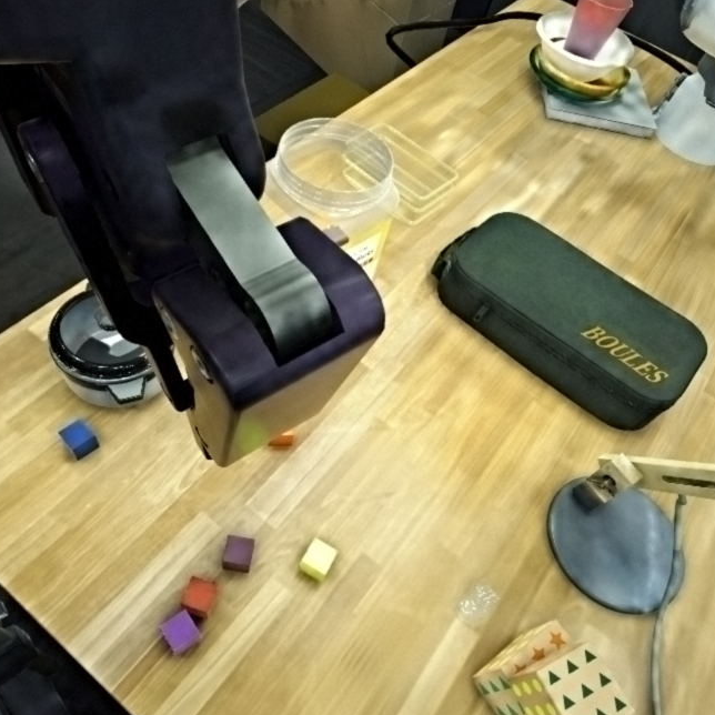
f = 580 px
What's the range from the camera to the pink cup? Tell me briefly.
The range from the camera to the pink cup is 1007 millimeters.
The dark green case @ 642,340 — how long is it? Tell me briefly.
The estimated length of the dark green case @ 642,340 is 319 millimeters.
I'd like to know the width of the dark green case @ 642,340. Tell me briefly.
For the dark green case @ 642,340, the width is 170 millimeters.
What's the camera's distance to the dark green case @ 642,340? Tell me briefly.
From where the picture was taken, the dark green case @ 642,340 is about 682 millimeters away.
